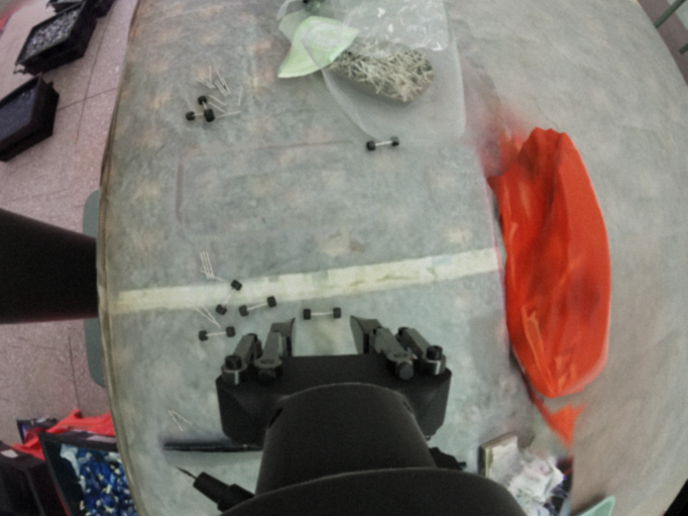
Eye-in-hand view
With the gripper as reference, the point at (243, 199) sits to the left.
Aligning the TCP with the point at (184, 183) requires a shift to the left.
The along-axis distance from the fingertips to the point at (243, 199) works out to 4.6 centimeters.
